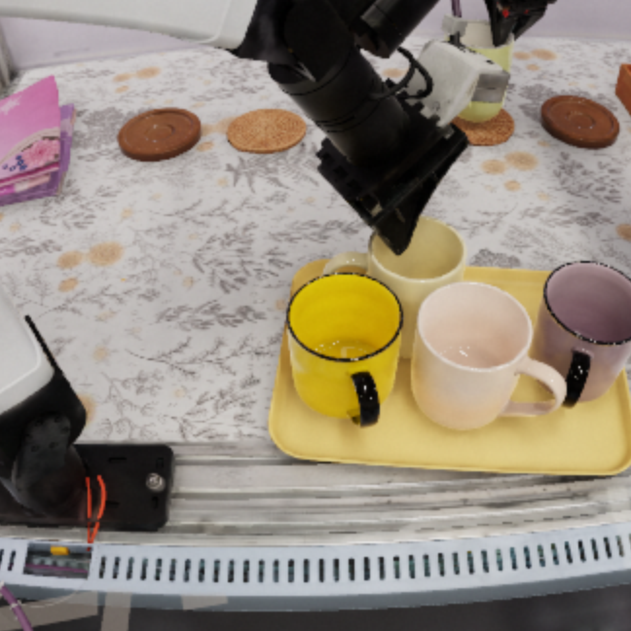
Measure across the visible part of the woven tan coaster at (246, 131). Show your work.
Physical size ≈ 9.8 cm
Edge pixels: (227, 131), (305, 131)
Size in the image = 305 − 227 = 78 px
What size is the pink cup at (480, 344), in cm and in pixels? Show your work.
Physical size ≈ 10.9 cm
Edge pixels: (468, 282), (495, 418)
Size in the image = √((495 − 468)² + (418 − 282)²) = 139 px
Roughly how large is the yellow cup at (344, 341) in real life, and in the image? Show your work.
Physical size ≈ 11.6 cm
Edge pixels: (344, 273), (344, 418)
Size in the image = 418 − 273 = 145 px
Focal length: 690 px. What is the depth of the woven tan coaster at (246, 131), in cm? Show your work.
Depth = focal length × physical size ÷ size in the image = 690 × 9.8 ÷ 78 = 86.7 cm
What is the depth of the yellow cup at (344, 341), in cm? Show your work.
Depth = focal length × physical size ÷ size in the image = 690 × 11.6 ÷ 145 = 55.2 cm
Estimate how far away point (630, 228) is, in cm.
66.2
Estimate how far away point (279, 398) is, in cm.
56.5
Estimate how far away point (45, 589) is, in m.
0.486
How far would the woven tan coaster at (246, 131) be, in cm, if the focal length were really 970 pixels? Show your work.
Depth = focal length × physical size ÷ size in the image = 970 × 9.8 ÷ 78 = 121.9 cm
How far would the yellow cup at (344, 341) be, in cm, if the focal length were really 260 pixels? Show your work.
Depth = focal length × physical size ÷ size in the image = 260 × 11.6 ÷ 145 = 20.8 cm
